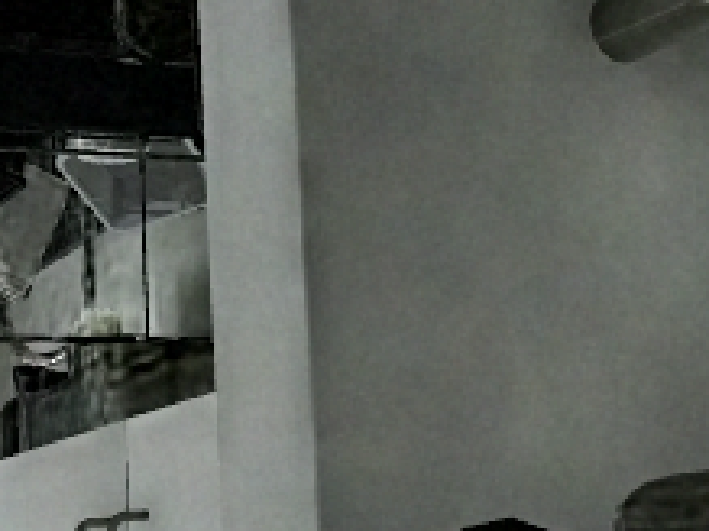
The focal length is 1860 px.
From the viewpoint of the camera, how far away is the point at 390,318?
175 millimetres

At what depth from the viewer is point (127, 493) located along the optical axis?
56.59 inches

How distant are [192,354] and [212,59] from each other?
71.69 inches

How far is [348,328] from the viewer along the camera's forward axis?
17.2cm

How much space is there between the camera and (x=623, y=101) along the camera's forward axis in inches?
7.65

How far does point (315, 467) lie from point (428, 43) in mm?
44

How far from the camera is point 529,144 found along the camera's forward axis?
0.187 metres

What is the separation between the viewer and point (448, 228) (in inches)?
7.08

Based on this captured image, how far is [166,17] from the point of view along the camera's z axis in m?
1.777

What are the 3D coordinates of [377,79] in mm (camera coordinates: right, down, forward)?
(2, -18, 179)

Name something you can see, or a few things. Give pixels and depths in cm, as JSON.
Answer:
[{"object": "black dish rack", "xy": [33, 69], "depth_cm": 180.3}]

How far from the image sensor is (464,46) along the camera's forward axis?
185 millimetres

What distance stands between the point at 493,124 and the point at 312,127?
21 millimetres

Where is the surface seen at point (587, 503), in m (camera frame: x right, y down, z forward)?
(0.023, 0.024, 0.183)
